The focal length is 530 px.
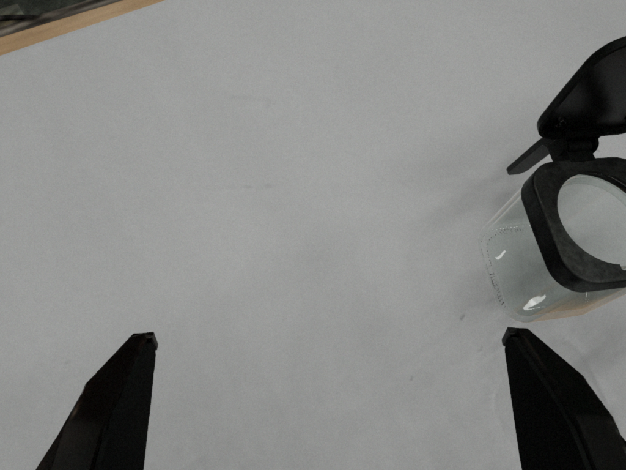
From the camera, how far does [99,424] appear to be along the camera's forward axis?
0.317ft

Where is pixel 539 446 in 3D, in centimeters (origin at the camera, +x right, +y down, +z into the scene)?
(4.6, 4.3, 10.8)

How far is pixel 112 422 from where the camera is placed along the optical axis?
0.323 feet

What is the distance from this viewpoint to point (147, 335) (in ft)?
0.402

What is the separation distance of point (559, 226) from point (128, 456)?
252 millimetres

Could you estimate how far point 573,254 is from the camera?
27.9cm

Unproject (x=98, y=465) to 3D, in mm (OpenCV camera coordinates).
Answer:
(-37, 40, 92)

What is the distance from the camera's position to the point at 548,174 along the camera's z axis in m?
0.299

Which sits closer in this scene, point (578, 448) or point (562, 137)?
point (578, 448)

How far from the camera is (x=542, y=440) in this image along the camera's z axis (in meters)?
0.107

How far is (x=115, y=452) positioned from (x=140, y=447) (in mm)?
16

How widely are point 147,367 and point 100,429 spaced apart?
0.024 m

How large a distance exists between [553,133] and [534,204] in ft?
0.138

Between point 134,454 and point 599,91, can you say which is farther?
point 599,91

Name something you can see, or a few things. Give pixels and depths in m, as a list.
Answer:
- clear jar (554, 239): 0.282 m

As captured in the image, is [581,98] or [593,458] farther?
[581,98]

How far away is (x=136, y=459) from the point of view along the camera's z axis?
0.366 ft

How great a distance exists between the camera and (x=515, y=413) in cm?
12.0
